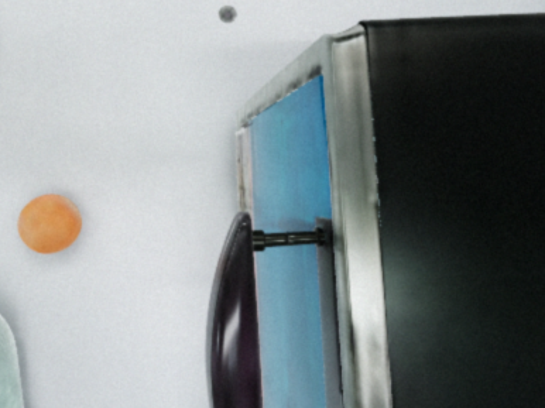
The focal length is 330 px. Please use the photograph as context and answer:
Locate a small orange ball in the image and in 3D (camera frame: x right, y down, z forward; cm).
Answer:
(64, 226), at (-20.0, 2.0, 27.8)

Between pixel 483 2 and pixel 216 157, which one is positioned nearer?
pixel 216 157

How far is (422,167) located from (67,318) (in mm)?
344

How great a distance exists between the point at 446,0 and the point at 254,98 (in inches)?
11.38

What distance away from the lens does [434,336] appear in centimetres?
17.9

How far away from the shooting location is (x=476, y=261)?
0.598 ft

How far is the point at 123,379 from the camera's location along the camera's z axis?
0.337 meters

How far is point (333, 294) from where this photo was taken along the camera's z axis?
0.597ft

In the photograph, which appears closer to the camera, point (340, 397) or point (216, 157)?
point (340, 397)

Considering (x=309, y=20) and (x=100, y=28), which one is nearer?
(x=100, y=28)

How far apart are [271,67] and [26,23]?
10.75 inches

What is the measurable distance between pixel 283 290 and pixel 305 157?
3.92 inches

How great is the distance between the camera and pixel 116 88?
313mm

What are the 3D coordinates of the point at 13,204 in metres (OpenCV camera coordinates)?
(-0.273, 0.000, 0.292)

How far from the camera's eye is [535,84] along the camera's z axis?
0.186 meters

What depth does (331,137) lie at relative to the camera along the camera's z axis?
169 mm

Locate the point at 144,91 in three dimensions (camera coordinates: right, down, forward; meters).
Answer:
(-0.141, -0.125, 0.322)

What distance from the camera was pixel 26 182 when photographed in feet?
0.964
